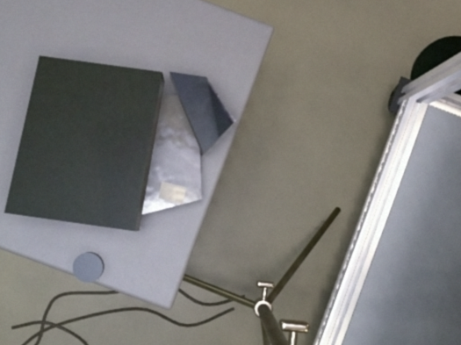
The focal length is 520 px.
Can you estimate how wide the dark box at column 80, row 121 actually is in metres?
Best guess: 0.185 m.
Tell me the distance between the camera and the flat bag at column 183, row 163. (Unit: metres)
0.780 m.
